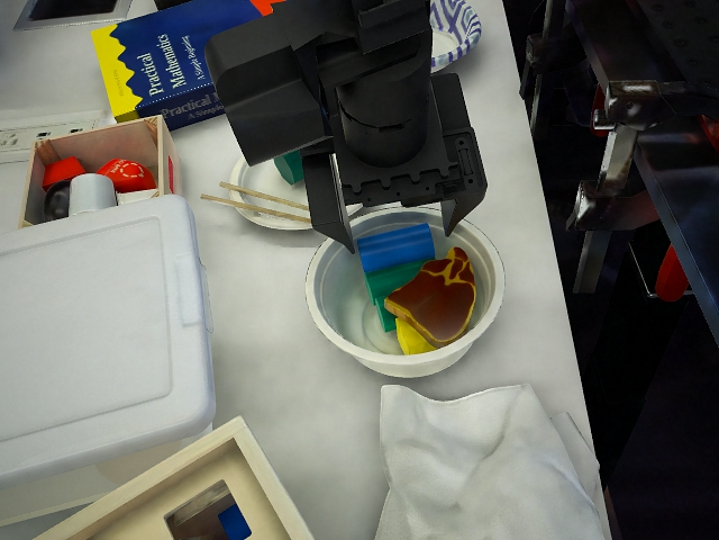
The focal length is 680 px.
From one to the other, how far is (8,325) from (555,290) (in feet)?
1.377

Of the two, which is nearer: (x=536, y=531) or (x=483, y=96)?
(x=536, y=531)

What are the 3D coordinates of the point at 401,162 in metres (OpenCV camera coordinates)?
(0.028, -0.072, 0.455)

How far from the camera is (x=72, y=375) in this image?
42.8 cm

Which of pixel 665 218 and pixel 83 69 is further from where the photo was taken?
pixel 83 69

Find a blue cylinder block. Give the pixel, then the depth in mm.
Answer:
(421, 242), 546 mm

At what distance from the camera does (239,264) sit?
2.066ft

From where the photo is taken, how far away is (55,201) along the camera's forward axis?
627 mm

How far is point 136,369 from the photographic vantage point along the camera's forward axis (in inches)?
16.77

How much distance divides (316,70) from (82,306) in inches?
9.30

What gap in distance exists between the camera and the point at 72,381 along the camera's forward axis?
0.425 m

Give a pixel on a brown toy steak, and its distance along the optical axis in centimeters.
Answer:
(437, 321), 51.1 centimeters

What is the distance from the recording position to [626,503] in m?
1.190

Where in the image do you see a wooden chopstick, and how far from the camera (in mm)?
[267,198], 651 mm

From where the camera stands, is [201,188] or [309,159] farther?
[201,188]

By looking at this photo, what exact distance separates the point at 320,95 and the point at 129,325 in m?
0.201

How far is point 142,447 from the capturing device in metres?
0.401

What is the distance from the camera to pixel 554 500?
42.3 centimetres

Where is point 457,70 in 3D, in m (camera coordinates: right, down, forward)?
(0.113, -0.229, 0.781)

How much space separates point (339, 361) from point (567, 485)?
20.4 centimetres
